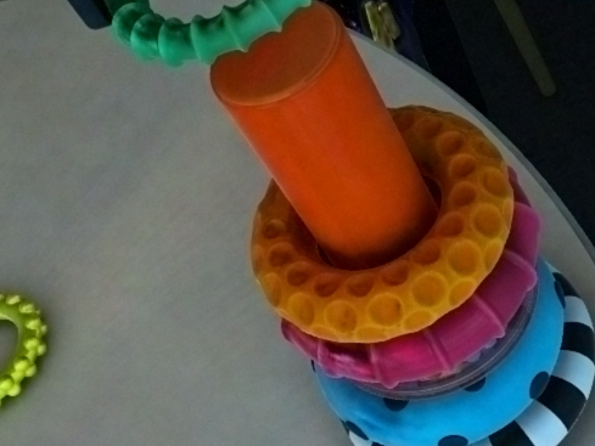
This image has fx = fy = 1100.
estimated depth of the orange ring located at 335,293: 33.0cm.
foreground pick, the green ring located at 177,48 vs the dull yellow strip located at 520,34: The green ring.
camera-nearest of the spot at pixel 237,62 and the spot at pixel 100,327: The spot at pixel 237,62.
